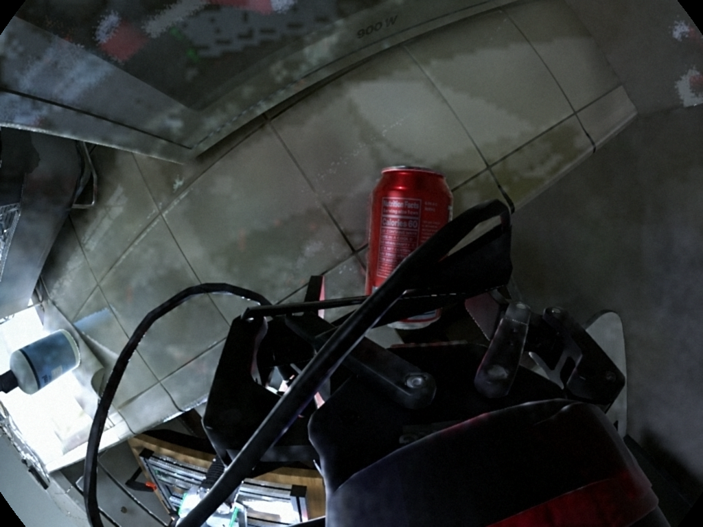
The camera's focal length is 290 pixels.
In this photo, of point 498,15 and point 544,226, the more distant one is point 544,226.
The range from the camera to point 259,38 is 13.0 centimetres.
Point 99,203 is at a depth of 26.2 centimetres.
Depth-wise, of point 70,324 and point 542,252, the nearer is point 70,324.
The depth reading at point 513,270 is 107.7 centimetres.
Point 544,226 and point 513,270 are 44.1 centimetres apart.
